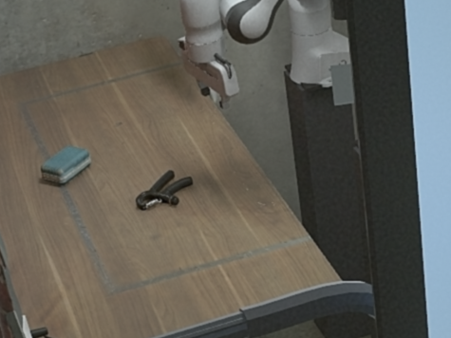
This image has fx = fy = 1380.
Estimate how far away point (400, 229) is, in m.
1.374
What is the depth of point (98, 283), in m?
3.052
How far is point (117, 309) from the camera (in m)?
2.954
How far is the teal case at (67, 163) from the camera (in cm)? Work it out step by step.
Real span: about 12.8 cm
Opposite edges: (45, 180), (86, 150)
Span in the image = sqrt((86 - 45)^2 + (180 - 150)^2) = 51 px
Depth = focal length * real span / span in the image = 1380 * 12.8 / 51 = 346.4 cm
